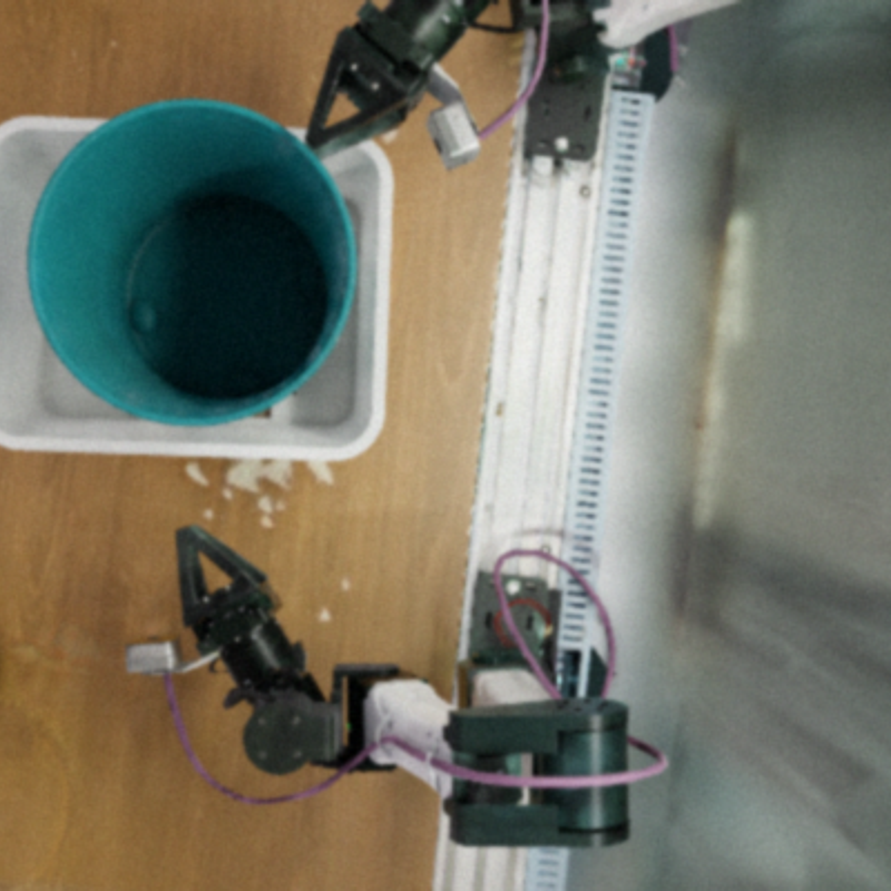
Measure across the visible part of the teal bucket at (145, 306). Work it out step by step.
Actual size ~ 24.7 cm
Opposite edges: (75, 146), (308, 378)
Size in pixels = sqrt((308 - 75)**2 + (378 - 146)**2) = 329 px
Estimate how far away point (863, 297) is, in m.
1.350
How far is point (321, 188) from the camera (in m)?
1.055
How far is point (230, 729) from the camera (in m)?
1.323
